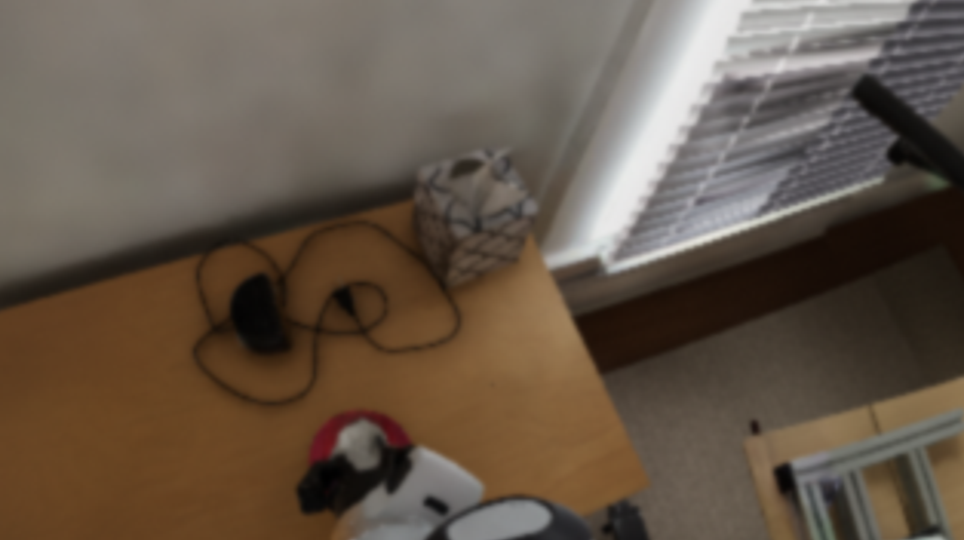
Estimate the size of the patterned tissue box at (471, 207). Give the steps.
Physical size ≈ 16.1 cm
Endpoints: (452, 159), (496, 269)
Size in the image = √((496 - 452)² + (269 - 159)²) = 118 px
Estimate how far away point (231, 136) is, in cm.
77.0
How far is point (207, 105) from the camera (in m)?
0.71
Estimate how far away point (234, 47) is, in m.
0.66
